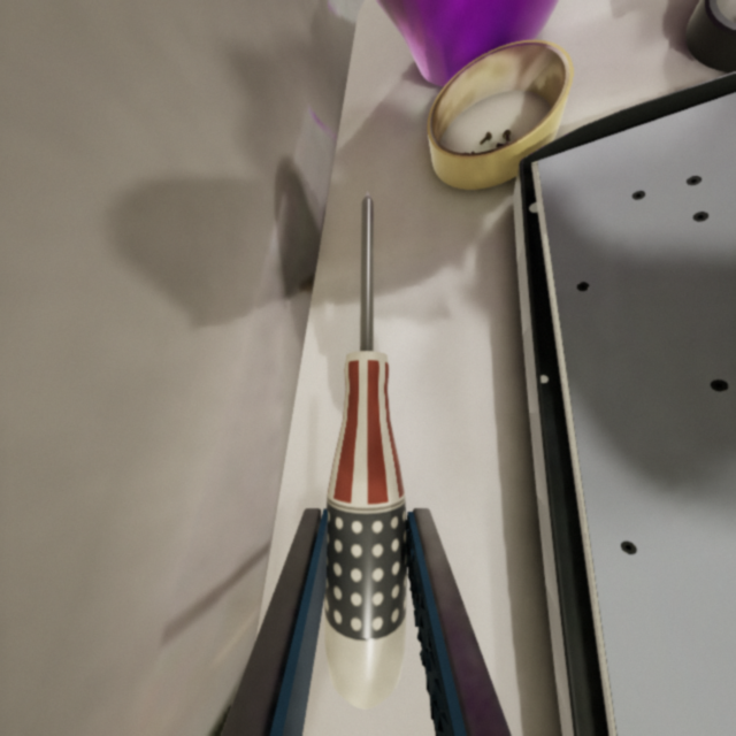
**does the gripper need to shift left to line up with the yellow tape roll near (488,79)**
no

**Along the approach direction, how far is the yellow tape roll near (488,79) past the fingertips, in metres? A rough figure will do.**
The yellow tape roll near (488,79) lies ahead of the gripper tips, along the gripper axis, by 0.14 metres.

